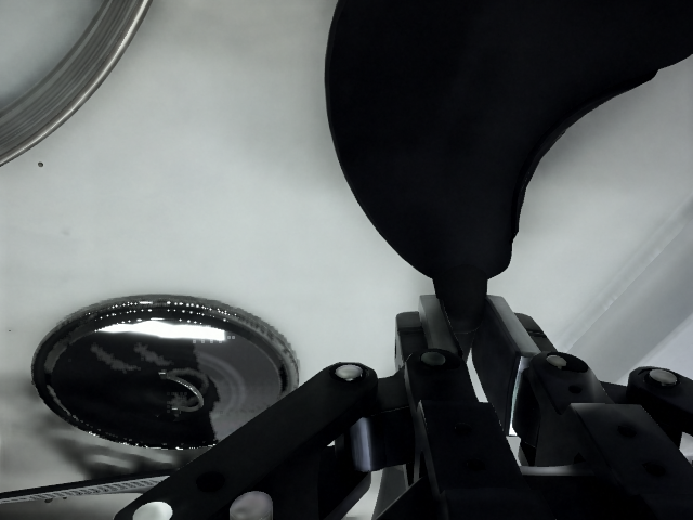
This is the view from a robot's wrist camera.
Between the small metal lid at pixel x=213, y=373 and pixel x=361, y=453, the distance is 11.6 centimetres.
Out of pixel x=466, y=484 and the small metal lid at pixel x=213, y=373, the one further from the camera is the small metal lid at pixel x=213, y=373.
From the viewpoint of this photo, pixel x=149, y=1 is 11.0 centimetres away.
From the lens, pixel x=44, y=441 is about 25.5 centimetres away.
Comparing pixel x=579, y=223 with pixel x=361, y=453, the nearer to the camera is pixel x=361, y=453.
